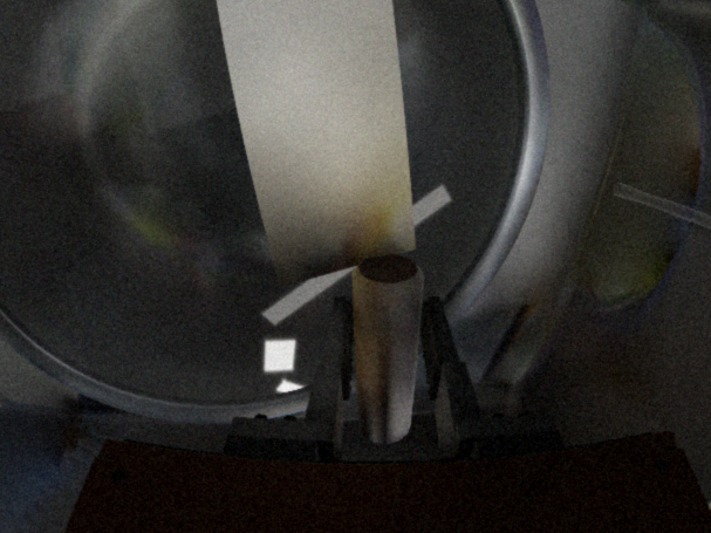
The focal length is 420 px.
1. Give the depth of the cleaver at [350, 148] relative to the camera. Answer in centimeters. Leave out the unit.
13.8
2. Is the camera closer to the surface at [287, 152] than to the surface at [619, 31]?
Yes.
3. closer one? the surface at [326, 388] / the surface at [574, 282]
surface at [326, 388]
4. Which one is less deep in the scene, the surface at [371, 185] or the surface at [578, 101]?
surface at [371, 185]
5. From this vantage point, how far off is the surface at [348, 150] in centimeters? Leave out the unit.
13.8
